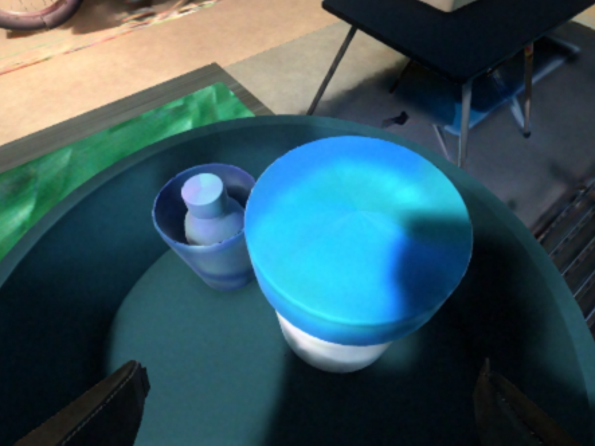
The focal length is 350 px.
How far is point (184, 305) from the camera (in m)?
0.220
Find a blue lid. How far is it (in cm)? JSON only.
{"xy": [344, 270], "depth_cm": 11.6}
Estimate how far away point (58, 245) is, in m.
0.178
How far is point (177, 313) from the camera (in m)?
0.217
